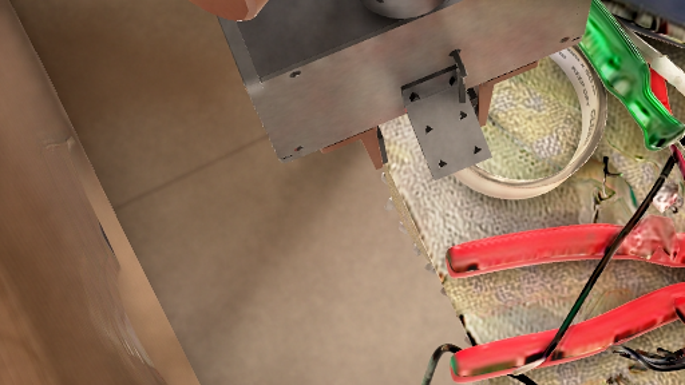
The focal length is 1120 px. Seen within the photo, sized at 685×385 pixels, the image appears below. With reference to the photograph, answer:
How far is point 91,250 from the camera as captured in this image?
112.6cm

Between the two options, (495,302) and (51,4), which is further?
(51,4)

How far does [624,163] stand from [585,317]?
86 millimetres

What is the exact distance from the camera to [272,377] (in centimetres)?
139.7

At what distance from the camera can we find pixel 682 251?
57.4cm

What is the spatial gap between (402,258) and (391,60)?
0.984 m

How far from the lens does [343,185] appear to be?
4.674ft

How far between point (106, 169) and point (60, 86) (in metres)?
0.126

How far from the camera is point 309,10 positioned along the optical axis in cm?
42.0

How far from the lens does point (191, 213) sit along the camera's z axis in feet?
4.682

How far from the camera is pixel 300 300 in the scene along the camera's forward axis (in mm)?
1408

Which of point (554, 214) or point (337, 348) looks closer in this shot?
point (554, 214)

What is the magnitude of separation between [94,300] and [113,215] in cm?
32.5

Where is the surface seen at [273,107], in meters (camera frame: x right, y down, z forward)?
(-0.027, -0.033, 0.435)

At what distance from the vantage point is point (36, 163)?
108.6 cm

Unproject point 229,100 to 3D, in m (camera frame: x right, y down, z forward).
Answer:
(-0.146, -0.118, 1.444)

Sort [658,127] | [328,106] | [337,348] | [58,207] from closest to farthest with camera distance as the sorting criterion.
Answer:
[328,106] < [658,127] < [58,207] < [337,348]
